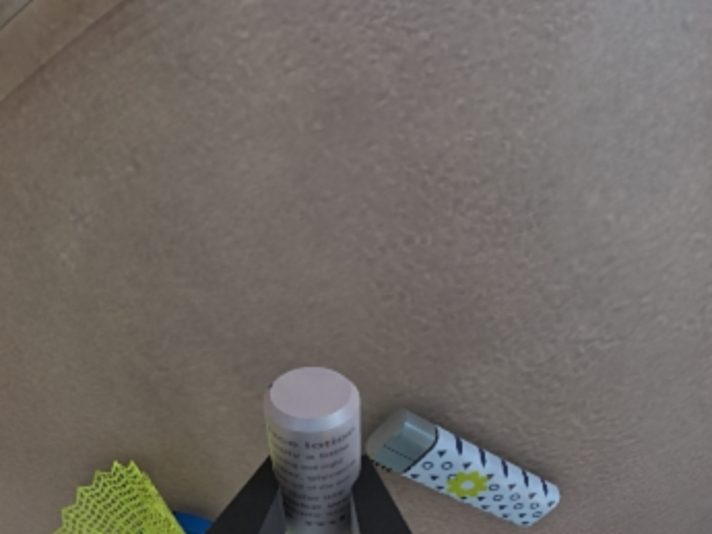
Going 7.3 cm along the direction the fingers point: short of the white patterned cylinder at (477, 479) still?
No.

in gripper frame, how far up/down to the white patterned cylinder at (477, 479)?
Down: 4.5 cm.

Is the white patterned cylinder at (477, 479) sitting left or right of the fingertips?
right

